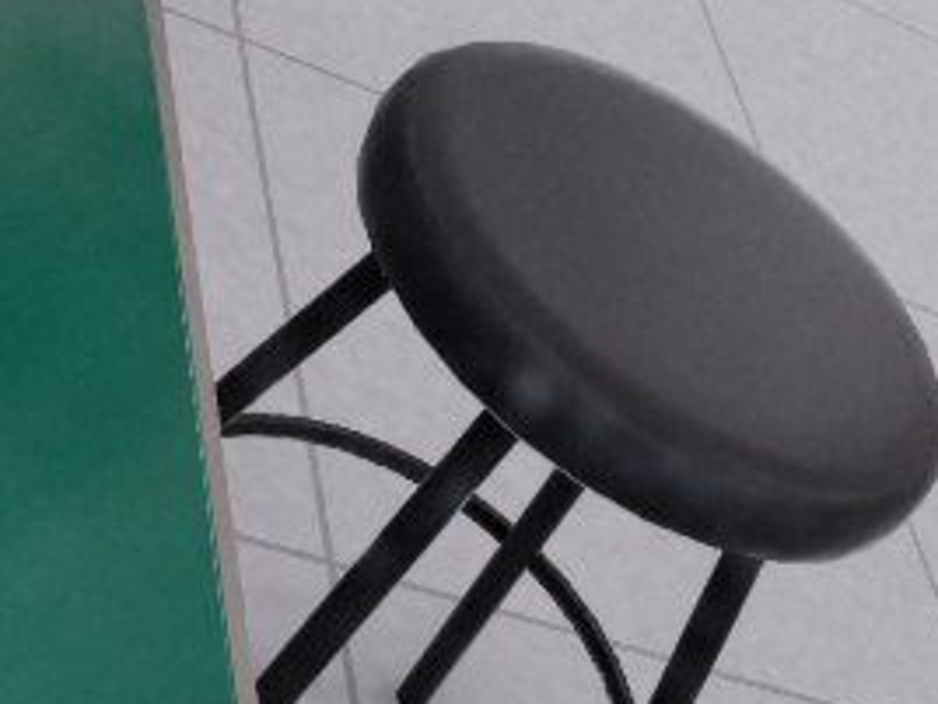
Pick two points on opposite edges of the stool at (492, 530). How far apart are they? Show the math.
Real size ≈ 29.3 cm
Edge pixels: (247, 354), (704, 682)
Apparent size = √((704 - 247)² + (682 - 354)²) = 563 px
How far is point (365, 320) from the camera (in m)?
1.851
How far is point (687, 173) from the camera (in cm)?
121.0
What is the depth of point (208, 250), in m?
1.802
